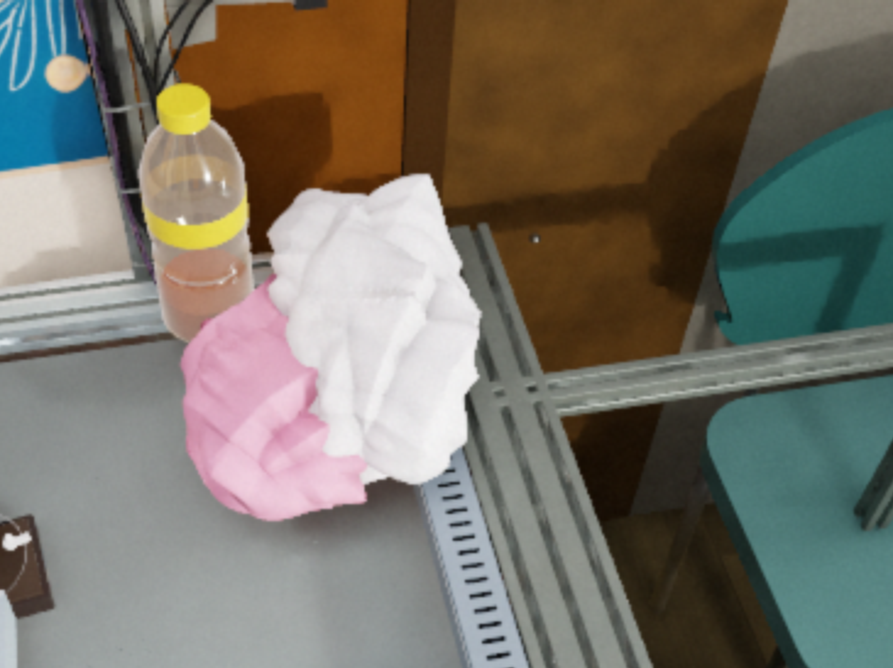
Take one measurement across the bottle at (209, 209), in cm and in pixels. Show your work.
Actual span ≈ 8.3 cm
Opposite edges: (144, 217), (247, 205)
Span in the image = √((247 − 144)² + (217 − 205)²) = 104 px
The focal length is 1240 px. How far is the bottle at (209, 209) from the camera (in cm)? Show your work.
Distance from the camera = focal length × actual span / span in the image = 1240 × 8.3 / 104 = 99.0 cm
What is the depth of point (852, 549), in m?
1.38
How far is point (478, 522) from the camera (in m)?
1.00
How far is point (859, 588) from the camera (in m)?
1.35
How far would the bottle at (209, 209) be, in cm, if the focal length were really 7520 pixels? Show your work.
Distance from the camera = focal length × actual span / span in the image = 7520 × 8.3 / 104 = 600.2 cm
